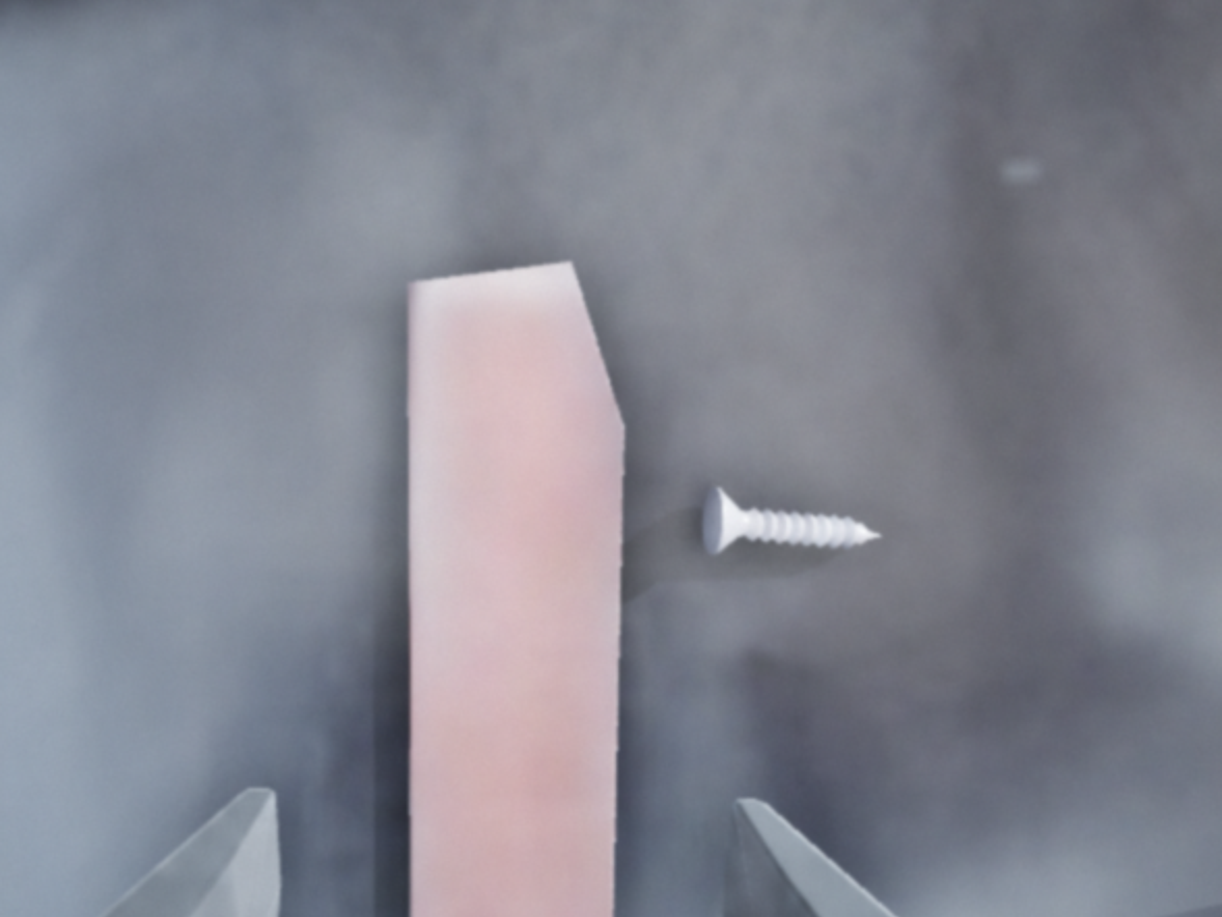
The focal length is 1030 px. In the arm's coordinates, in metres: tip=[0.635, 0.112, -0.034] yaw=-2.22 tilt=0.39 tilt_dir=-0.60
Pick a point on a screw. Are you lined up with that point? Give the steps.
Screw: pixel (720, 534)
Spot straight below the gripper: (502, 802)
Gap right in the picture: about 0.024 m
Gap up in the picture: about 0.032 m
Picture right, in the arm's axes = (cos(yaw), sin(yaw)) = (cos(-2.22), sin(-2.22)) = (-0.605, -0.797)
Picture up, in the arm's axes = (-sin(yaw), cos(yaw)) = (0.797, -0.605)
Move = gap right * picture right + gap up * picture up = 0.024 * (-0.605, -0.797) + 0.032 * (0.797, -0.605) = (0.011, -0.038) m
Goal = tip + move = (0.635, 0.112) + (0.011, -0.038) = (0.646, 0.074) m
Length of the move = sqrt(0.011^2 + (-0.038)^2) = 0.040 m
Lined up (within 0.02 m)? 0.040 >= 0.02, so no
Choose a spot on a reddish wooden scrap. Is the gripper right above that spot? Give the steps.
Reddish wooden scrap: pixel (490, 538)
Spot straight below the gripper: (502, 802)
Gap right in the picture: about -0.002 m
Gap up in the picture: about 0.030 m
Picture right, in the arm's axes = (cos(yaw), sin(yaw)) = (cos(-2.22), sin(-2.22)) = (-0.605, -0.797)
Picture up, in the arm's axes = (-sin(yaw), cos(yaw)) = (0.797, -0.605)
Move = gap right * picture right + gap up * picture up = -0.002 * (-0.605, -0.797) + 0.030 * (0.797, -0.605) = (0.025, -0.017) m
Goal = tip + move = (0.635, 0.112) + (0.025, -0.017) = (0.660, 0.095) m
Length of the move = sqrt(0.025^2 + (-0.017)^2) = 0.030 m
Lined up (within 0.02 m)? 0.030 >= 0.02, so no
